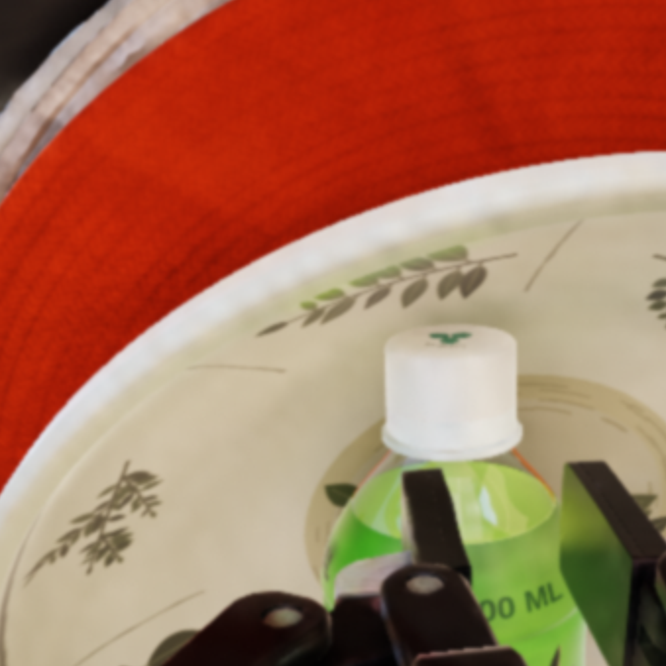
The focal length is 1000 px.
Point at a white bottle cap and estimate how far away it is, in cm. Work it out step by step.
Pixel: (433, 360)
Endpoints: (385, 373), (516, 373)
Size in pixels = 516 - 385 = 131 px
Real size ≈ 2.9 cm
Depth = focal length * real size / size in pixels = 1000 * 2.9 / 131 = 22.1 cm
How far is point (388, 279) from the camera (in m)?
0.231
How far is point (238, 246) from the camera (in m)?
0.250
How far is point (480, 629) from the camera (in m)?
0.117
